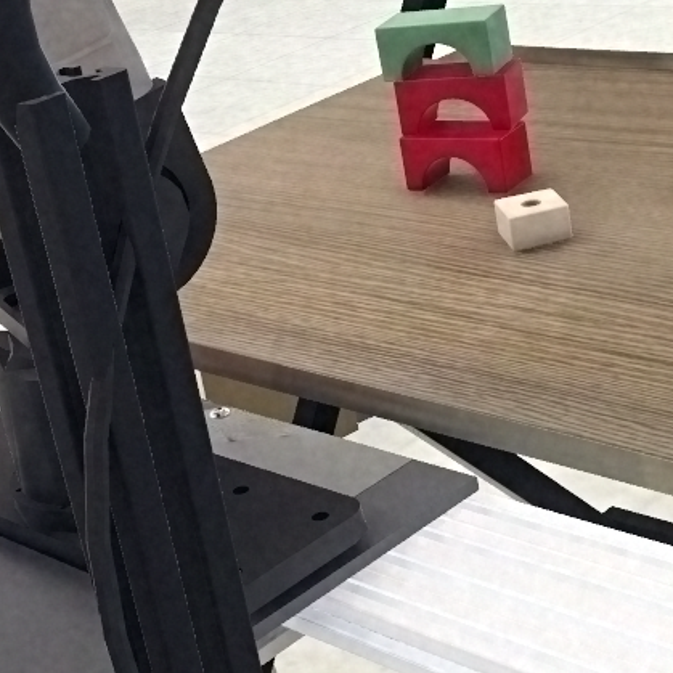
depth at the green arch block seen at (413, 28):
34.3 inches
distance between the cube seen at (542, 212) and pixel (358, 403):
6.1 inches
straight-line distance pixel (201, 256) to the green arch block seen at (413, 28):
12.9 inches
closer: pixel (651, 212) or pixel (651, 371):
pixel (651, 371)
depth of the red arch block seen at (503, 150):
34.4 inches
